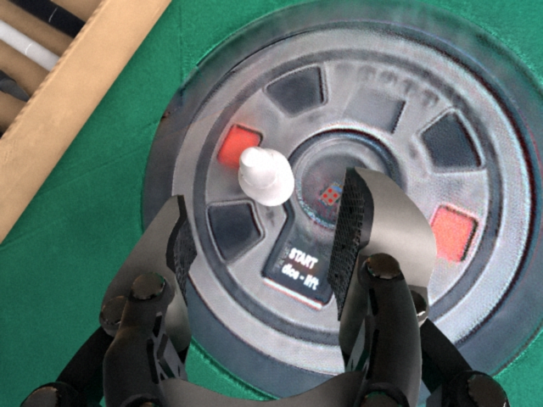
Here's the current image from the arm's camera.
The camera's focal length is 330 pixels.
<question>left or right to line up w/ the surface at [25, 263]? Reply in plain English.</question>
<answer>In this image, the surface at [25, 263] sits on the gripper's left.</answer>
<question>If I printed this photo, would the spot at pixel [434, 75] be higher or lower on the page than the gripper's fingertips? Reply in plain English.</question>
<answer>The spot at pixel [434, 75] is higher in the photo.</answer>
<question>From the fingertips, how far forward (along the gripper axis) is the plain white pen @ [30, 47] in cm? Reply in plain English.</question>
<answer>The gripper's remaining advance to be level with the plain white pen @ [30, 47] is 13.3 centimeters.</answer>
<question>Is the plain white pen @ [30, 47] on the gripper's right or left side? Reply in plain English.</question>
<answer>The side of the gripper that the plain white pen @ [30, 47] is on is the left.</answer>
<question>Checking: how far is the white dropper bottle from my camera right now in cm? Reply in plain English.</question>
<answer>The camera is separated from the white dropper bottle by 13.5 centimeters.</answer>
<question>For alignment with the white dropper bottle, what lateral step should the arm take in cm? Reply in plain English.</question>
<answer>Relative to the jaws, the side-to-side position of the white dropper bottle is 0.2 centimeters to the left.</answer>
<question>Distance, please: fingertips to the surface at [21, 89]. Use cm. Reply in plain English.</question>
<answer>The surface at [21, 89] lies roughly 19.6 centimeters from the fingertips.</answer>
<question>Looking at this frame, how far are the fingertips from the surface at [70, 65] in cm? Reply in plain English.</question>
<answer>From the fingertips, the distance to the surface at [70, 65] comes to 14.5 centimeters.</answer>
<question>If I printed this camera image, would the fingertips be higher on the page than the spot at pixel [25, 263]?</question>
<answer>Yep.</answer>
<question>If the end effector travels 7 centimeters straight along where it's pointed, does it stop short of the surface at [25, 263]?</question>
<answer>Nope</answer>
